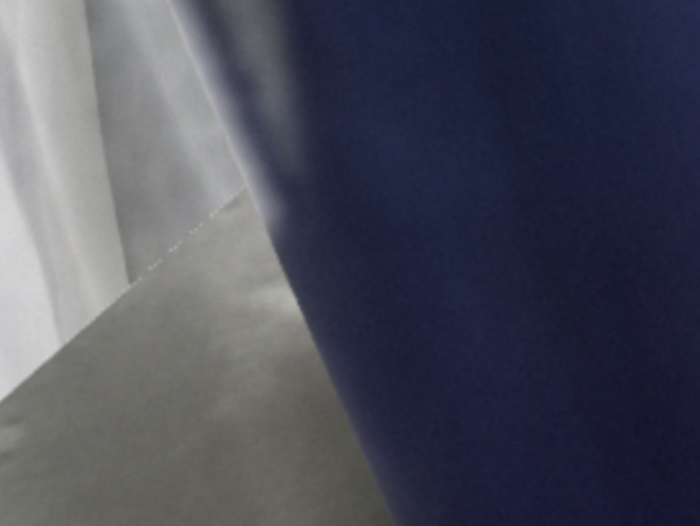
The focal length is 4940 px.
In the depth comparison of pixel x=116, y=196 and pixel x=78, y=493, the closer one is pixel x=78, y=493.
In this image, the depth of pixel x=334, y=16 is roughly 0.381 m.
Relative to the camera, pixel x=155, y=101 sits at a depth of 1.084 m.
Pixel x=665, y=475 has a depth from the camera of 0.408 m.
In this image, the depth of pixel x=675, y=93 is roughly 0.381 m.
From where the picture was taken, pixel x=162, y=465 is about 0.466 m away.
